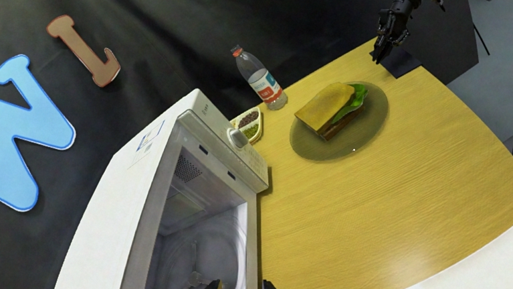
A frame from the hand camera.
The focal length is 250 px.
Side offset from my fingertips to the surface at (112, 261)? Use centimeters. Format: JSON Positive means left.
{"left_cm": 14.7}
Would a move to the left bring the gripper in line with the surface at (208, 274)? Format: JSON
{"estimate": true}
i need the depth for the surface at (208, 274)
Use centimeters. Format: JSON
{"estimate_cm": 43.0}
find the forward offset of the surface at (112, 261) from the fingertips along the gripper's pointing direction
Use centimeters. Format: JSON
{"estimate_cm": 14.7}
Left or right of the claw is the surface at (228, 239)? Format: JSON
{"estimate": "left"}
How far must you still advance to be level with the surface at (228, 239)? Use centimeters. Format: JSON
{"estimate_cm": 37.5}
